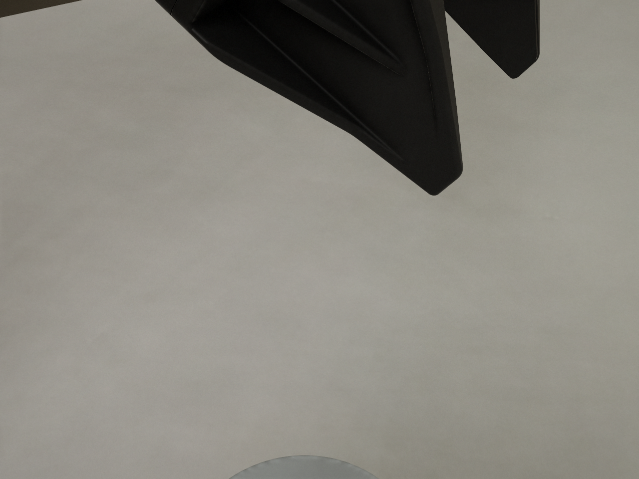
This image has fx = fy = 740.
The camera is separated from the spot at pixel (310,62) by 19.0 cm.
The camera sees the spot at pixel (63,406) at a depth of 31.5 cm.
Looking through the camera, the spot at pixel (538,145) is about 47.3 cm away.
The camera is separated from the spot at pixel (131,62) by 53.9 cm.
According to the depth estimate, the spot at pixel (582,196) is 43.4 cm from the camera.
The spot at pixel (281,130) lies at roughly 47.7 cm from the camera.
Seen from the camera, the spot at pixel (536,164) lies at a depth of 45.7 cm.
